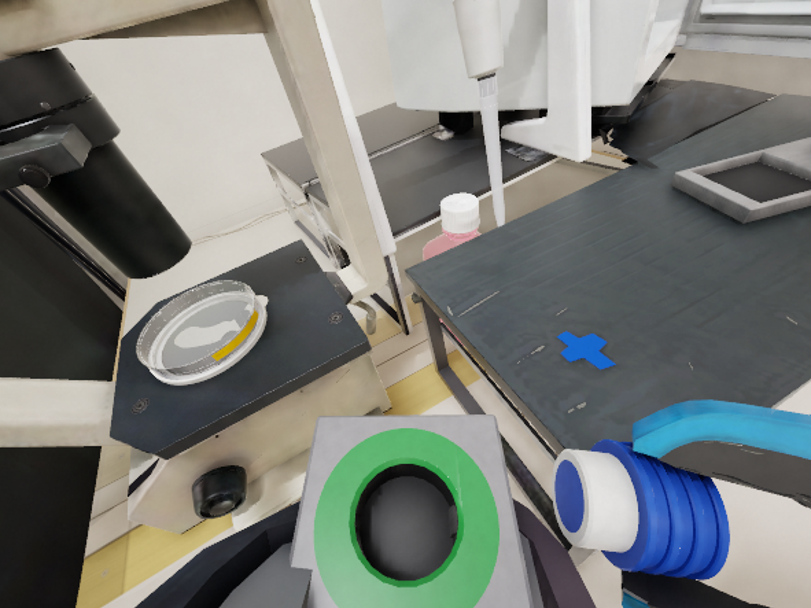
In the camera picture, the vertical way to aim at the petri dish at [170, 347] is up.
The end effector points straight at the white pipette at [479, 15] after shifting 5.7 cm right and 32.5 cm up.
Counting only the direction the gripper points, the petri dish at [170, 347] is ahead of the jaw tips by 14.6 cm.
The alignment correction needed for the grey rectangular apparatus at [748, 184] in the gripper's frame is 32.1 cm right and 20.8 cm up.
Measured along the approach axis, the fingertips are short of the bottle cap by 24.3 cm.
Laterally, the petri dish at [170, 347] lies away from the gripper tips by 17.7 cm left.
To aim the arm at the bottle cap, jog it 5.9 cm right and 18.3 cm up.
